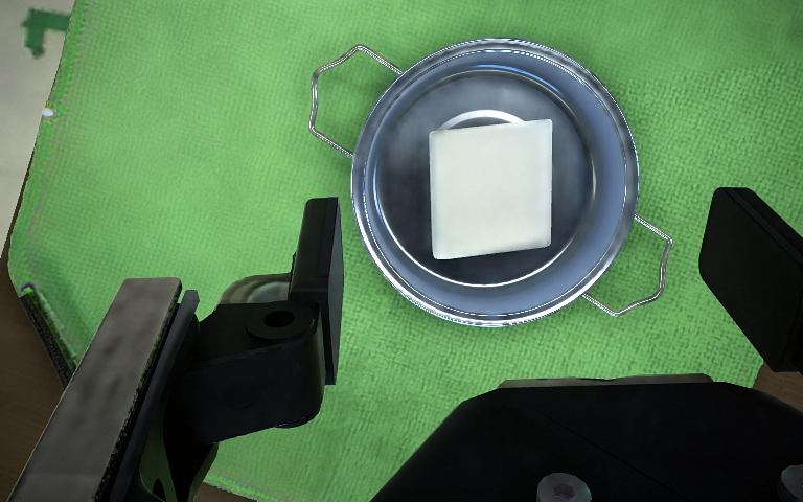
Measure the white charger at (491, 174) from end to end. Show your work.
Real size ≈ 4.5 cm
Edges: (490, 125), (493, 252)
Size in the image = √((493 - 490)² + (252 - 125)²) = 127 px
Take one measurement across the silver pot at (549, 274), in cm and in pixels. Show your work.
Real size ≈ 9.9 cm
Edges: (482, 37), (498, 327)
Size in the image = √((498 - 482)² + (327 - 37)²) = 290 px
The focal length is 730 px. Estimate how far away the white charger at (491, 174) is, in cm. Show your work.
Distance from the camera = focal length × real size / size in the image = 730 × 4.5 / 127 = 25.9 cm
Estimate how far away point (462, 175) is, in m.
0.256
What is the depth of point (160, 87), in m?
0.277
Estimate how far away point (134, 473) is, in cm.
8.4
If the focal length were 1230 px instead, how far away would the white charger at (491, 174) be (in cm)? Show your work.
Distance from the camera = focal length × real size / size in the image = 1230 × 4.5 / 127 = 43.6 cm
